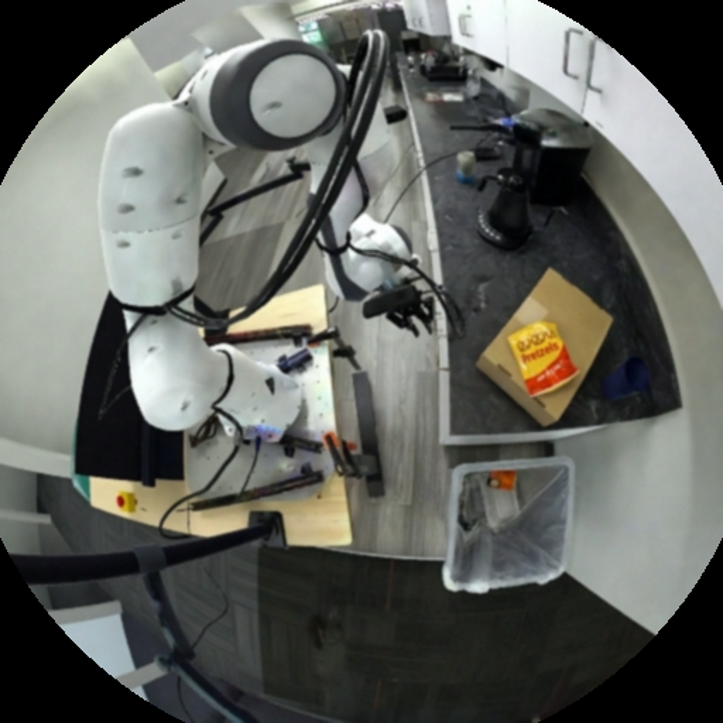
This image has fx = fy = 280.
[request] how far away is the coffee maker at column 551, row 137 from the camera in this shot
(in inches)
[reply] 19.2
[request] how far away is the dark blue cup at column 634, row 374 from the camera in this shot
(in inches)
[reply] 16.6
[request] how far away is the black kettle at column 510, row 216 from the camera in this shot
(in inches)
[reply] 24.2
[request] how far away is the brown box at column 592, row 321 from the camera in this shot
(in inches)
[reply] 19.1
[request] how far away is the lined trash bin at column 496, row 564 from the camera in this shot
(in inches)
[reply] 23.9
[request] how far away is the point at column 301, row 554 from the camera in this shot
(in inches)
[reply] 50.6
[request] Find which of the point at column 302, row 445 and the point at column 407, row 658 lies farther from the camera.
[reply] point at column 407, row 658
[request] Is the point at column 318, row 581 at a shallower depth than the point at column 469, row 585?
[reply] No
